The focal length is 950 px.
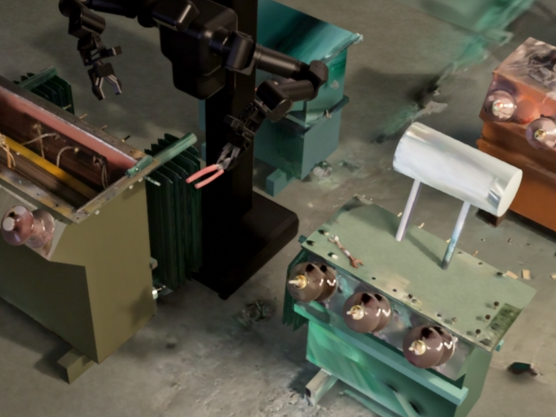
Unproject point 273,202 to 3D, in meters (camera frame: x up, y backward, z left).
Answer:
(0.030, -4.580, 0.022)

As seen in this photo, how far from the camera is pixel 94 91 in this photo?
11.491 ft

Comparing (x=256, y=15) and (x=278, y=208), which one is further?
(x=278, y=208)

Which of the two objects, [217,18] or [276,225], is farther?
[276,225]

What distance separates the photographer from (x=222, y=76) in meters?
3.794

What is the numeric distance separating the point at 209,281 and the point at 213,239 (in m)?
0.213

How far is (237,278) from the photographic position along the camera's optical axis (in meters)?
4.242

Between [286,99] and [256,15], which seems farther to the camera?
[256,15]

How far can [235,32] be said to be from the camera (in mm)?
3508

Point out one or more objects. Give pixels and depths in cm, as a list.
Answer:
- red handled pliers [201, 173]: 335.6 cm

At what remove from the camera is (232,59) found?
3507 mm

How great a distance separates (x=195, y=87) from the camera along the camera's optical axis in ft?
12.266

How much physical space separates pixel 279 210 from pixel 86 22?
143.3 cm

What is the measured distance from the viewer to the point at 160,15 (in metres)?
3.467

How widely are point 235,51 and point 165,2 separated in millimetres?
313

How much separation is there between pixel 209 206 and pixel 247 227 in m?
0.202

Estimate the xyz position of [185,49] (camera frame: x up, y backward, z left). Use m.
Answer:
(0.608, -3.614, 0.355)

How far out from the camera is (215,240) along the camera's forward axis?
436.0 centimetres
